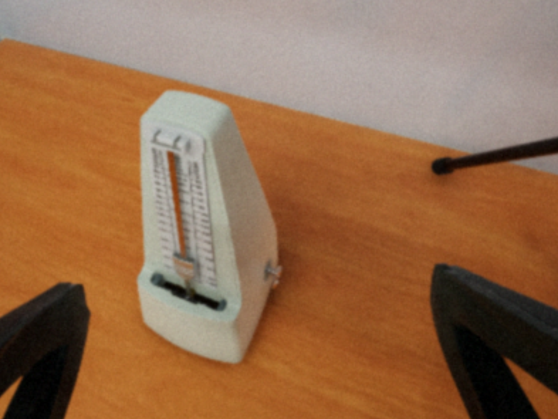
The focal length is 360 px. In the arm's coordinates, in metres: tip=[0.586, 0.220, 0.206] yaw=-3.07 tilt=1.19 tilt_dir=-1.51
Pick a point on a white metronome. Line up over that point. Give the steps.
White metronome: at (189, 290)
Spot straight below the gripper: (257, 416)
Error right in the picture ~ -0.044 m
Error up in the picture ~ 0.067 m
Picture right, in the arm's axes = (cos(yaw), sin(yaw)) = (cos(-3.07), sin(-3.07)) = (-0.997, -0.072)
Picture up, in the arm's axes = (-sin(yaw), cos(yaw)) = (0.072, -0.997)
Move = error right * picture right + error up * picture up = -0.044 * (-0.997, -0.072) + 0.067 * (0.072, -0.997) = (0.049, -0.064) m
Target = tip + move = (0.586, 0.220) + (0.049, -0.064) = (0.635, 0.156) m
Distance to move = sqrt(0.049**2 + (-0.064)**2) = 0.081 m
Already lined up (within 0.02 m)? 0.081 >= 0.02, so no
